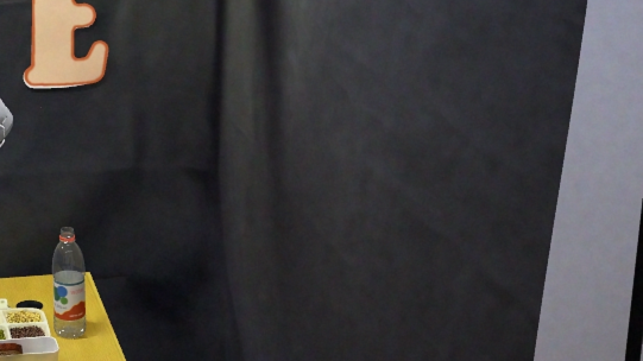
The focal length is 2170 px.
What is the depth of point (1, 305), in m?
4.383
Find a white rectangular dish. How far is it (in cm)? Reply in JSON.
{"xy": [35, 348], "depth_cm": 420.1}
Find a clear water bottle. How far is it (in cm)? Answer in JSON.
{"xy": [68, 289], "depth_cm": 425.8}
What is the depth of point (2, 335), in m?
4.287
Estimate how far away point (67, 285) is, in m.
4.255
